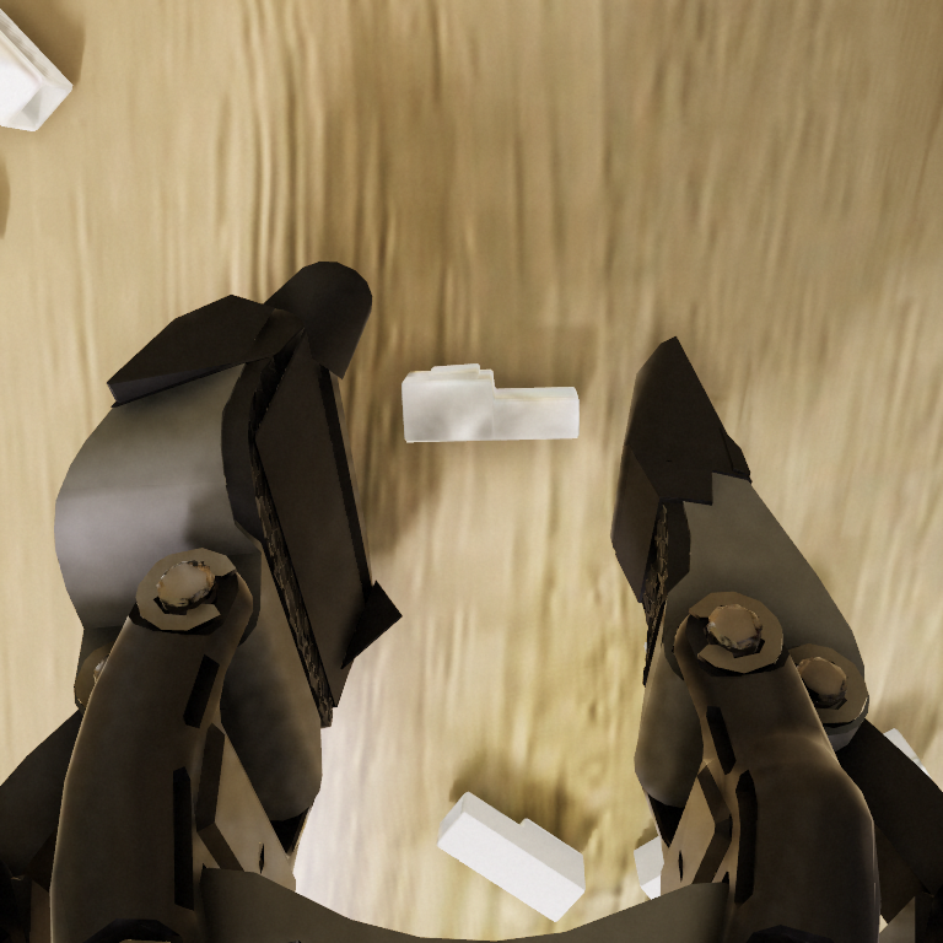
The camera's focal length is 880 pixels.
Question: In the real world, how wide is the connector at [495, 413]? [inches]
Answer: 0.4

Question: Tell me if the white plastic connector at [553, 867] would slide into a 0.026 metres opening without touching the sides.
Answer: yes

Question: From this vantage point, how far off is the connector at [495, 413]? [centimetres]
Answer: 12.8

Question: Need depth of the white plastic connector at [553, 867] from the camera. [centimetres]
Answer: 15.0

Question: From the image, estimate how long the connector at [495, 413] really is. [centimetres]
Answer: 2.5

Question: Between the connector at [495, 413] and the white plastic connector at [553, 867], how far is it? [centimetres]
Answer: 8.0

